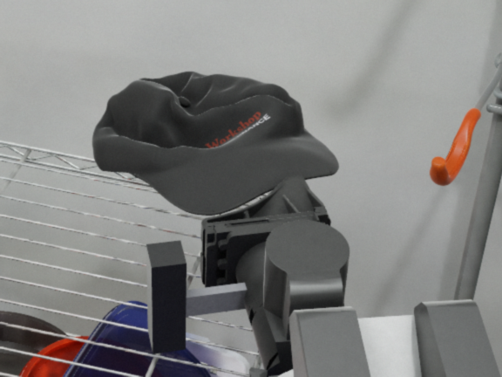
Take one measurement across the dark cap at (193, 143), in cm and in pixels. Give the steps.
Actual span ≈ 21.7 cm
Edge pixels: (92, 143), (323, 143)
Span in pixels = 323 - 92 = 231 px
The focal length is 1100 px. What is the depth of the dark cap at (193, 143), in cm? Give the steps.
Depth = focal length · actual span / span in pixels = 1100 · 21.7 / 231 = 103.3 cm
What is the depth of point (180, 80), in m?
1.101
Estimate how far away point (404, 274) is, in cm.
175.4
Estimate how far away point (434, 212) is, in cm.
167.6
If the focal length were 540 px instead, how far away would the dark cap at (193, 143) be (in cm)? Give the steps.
Depth = focal length · actual span / span in pixels = 540 · 21.7 / 231 = 50.7 cm
